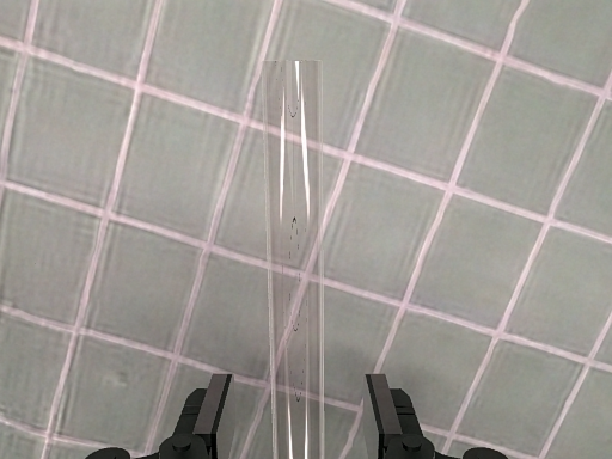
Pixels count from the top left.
The surface at (x=49, y=121) - up or down from the tool axis in the wrist image?
up

Which is closer, the surface at (x=184, y=220) or the clear tube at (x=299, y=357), to the gripper fingertips?
the clear tube

how far r the fingers from the surface at (x=502, y=423)
Answer in meters.
0.095 m

The surface at (x=49, y=121): still ahead of the fingertips after they advance 0.02 m in the direction they face? Reply YES or NO.
YES

How far do the fingertips need to slide left or right to match up with the surface at (x=49, y=121) (meters)?
left by 0.086 m

